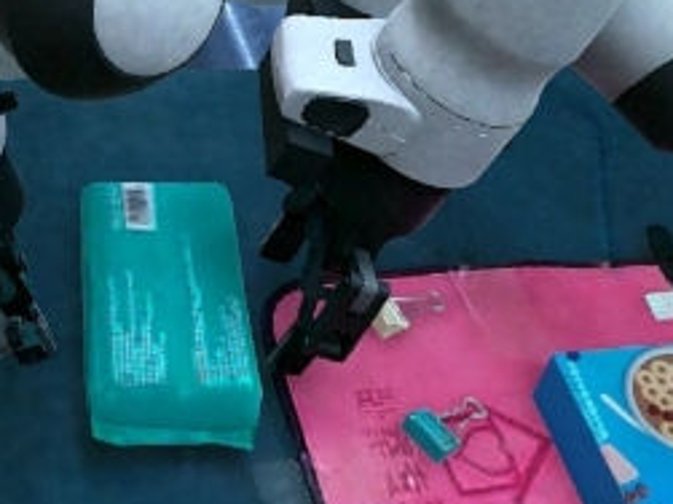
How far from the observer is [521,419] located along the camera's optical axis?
0.762m

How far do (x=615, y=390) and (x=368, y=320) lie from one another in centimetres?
16.4

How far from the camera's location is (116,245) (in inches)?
28.88

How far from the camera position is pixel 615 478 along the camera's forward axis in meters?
0.693

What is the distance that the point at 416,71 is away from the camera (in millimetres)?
605

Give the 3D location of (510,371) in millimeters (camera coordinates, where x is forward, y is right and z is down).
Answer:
(788, 108, 75)

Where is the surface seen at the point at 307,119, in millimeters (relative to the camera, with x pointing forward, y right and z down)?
(614, -15, -66)

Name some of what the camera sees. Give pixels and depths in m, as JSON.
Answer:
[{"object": "teal binder clip", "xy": [414, 422], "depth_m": 0.727}, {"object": "teal package", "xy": [186, 320], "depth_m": 0.704}]

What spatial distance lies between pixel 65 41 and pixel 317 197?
286 millimetres

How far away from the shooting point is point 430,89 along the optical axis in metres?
0.604

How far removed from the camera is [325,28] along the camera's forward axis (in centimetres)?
63.9

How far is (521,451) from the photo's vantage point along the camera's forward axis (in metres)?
0.745

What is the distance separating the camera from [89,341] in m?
0.685

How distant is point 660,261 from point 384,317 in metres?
0.228

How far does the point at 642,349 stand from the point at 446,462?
5.54 inches
